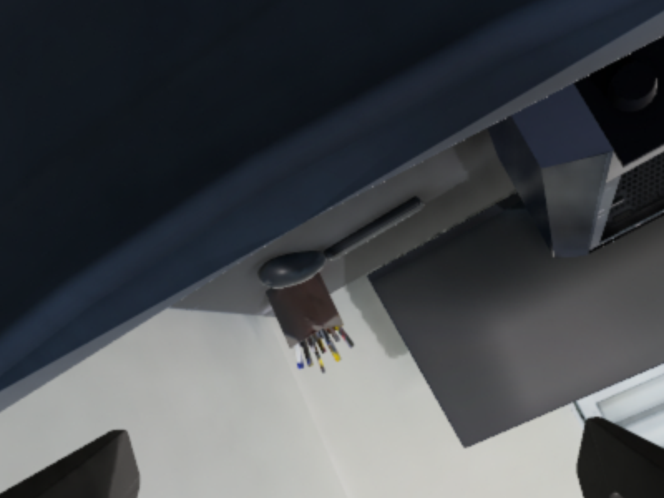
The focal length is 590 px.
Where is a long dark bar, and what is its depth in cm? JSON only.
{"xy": [346, 244], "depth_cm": 89.7}
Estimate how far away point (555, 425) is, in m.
1.037
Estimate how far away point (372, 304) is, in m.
1.163
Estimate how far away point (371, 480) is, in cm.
115.2
